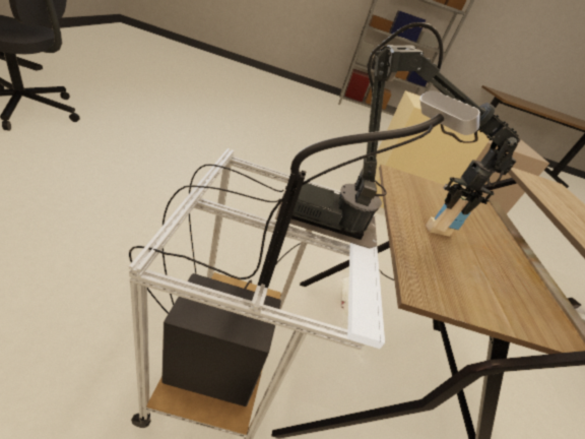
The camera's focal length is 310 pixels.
I need to know: is the spot at (x=235, y=314) nearer the camera than the spot at (x=134, y=330) is? Yes or no?
=> no
In terms of distance to the camera, which is greater: the spot at (x=512, y=312) or the spot at (x=247, y=393)?
=> the spot at (x=247, y=393)
How far is the spot at (x=459, y=294) from where the picture was taken? A rough figure will do.
=> 66 centimeters
What is the distance between the camera and the spot at (x=453, y=190)? A rough figure will do.
=> 66 centimeters
Need depth of the spot at (x=495, y=336) from the camera. A rough figure will do.
=> 61 centimeters
What distance separates the spot at (x=459, y=294) from the spot at (x=495, y=336)? A rough figure will do.
=> 10 centimeters
